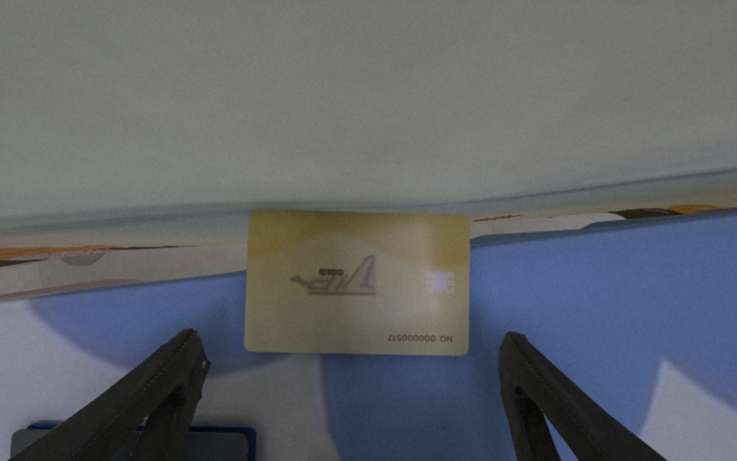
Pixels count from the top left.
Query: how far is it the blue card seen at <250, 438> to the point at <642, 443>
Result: I'd say 120 mm.
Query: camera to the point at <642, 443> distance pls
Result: About 61 mm from the camera.
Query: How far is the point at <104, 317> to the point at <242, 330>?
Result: approx 53 mm
